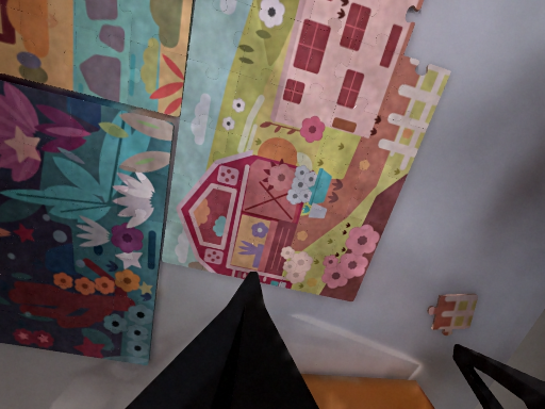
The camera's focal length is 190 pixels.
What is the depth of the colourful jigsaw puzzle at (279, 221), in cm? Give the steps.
Physical span ≈ 6.4 cm
Opposite edges: (250, 215), (307, 228)
Apparent span = √((307 - 250)² + (228 - 215)²) = 58 px
Depth = focal length · physical span / apparent span = 190 · 6.4 / 58 = 21.0 cm
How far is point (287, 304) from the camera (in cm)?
24.1
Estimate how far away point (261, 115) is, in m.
0.18
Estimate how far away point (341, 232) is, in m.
0.21
